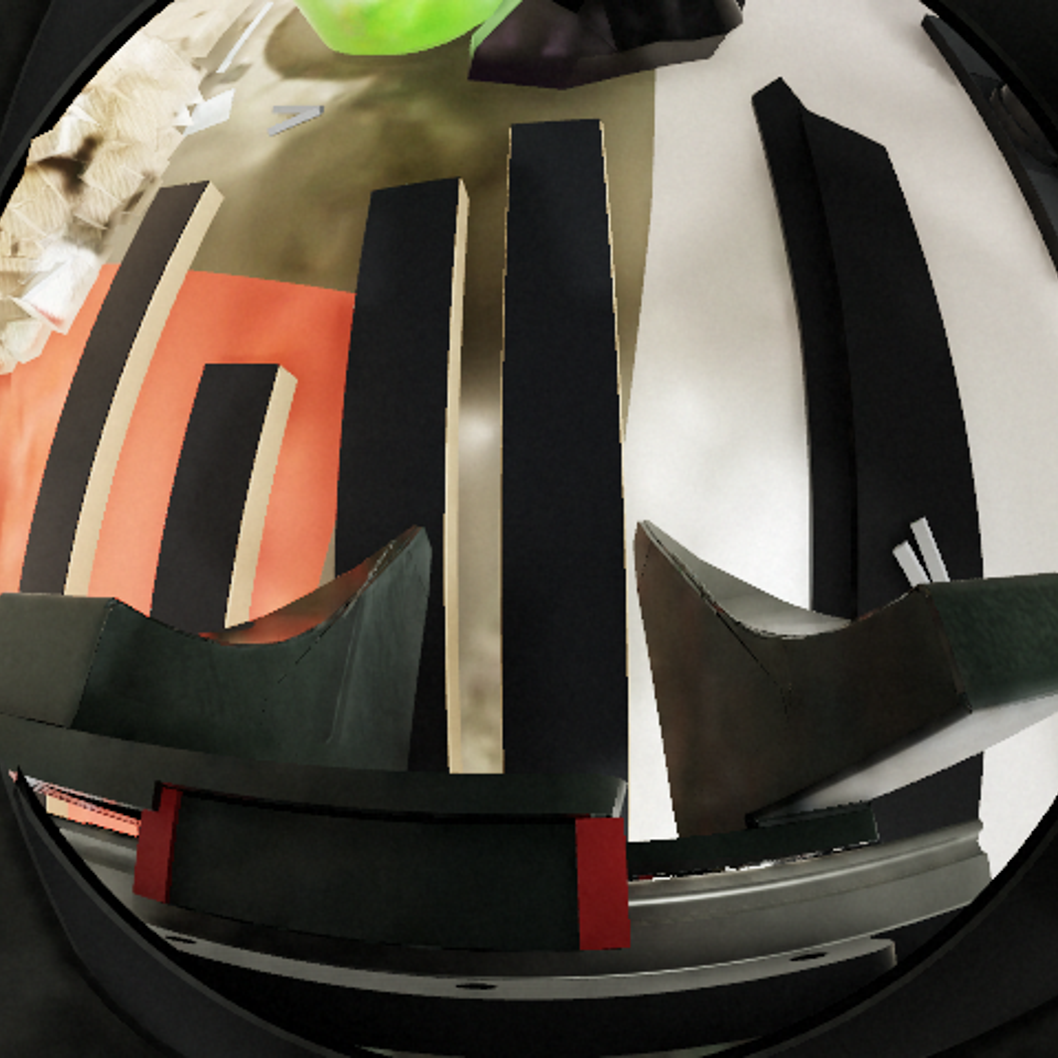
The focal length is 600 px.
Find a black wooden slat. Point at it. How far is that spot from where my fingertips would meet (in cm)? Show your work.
Where the fingertips would meet: pixel (528, 517), depth ~ 14.7 cm
Black wooden slat: pixel (571, 278), depth ~ 20.0 cm
Forward = object depth - fingertip depth = 20.0 - 14.7 = 5.3 cm
Right of the fingertips ~ 1.2 cm
Down from the fingertips ~ -8.7 cm
Total distance = sqrt(forward**2 + right**2 + down**2) = sqrt(5.3**2 + 1.2**2 + (-8.7)**2) = 10.3 cm
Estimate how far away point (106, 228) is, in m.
0.248
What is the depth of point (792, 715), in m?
0.061
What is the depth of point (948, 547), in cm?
17.8
